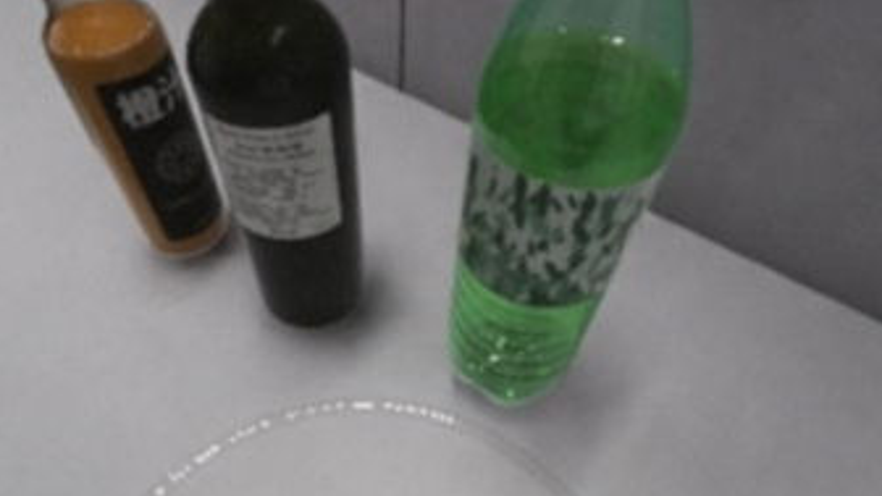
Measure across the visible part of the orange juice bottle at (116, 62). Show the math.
Real size ≈ 4.9 cm
Endpoints: (63, 88), (167, 39)
Size in the image = √((167 − 63)² + (88 − 39)²) = 115 px
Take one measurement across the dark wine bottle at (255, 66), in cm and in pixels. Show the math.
Real size ≈ 5.8 cm
Endpoints: (186, 73), (351, 58)
Size in the image = √((351 − 186)² + (73 − 58)²) = 166 px
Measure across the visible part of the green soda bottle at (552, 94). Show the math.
Real size ≈ 5.8 cm
Endpoints: (478, 81), (687, 119)
Size in the image = √((687 − 478)² + (119 − 81)²) = 212 px
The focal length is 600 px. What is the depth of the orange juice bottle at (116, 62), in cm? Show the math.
Depth = focal length × real size / size in the image = 600 × 4.9 / 115 = 25.6 cm
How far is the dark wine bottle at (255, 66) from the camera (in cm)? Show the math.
Depth = focal length × real size / size in the image = 600 × 5.8 / 166 = 21.0 cm
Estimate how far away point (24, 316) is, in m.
0.327
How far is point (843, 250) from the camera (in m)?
0.314
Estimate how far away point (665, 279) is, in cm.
34.1
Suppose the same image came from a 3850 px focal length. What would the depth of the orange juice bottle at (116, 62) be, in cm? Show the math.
Depth = focal length × real size / size in the image = 3850 × 4.9 / 115 = 164.0 cm
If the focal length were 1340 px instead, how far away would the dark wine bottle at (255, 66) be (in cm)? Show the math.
Depth = focal length × real size / size in the image = 1340 × 5.8 / 166 = 46.8 cm
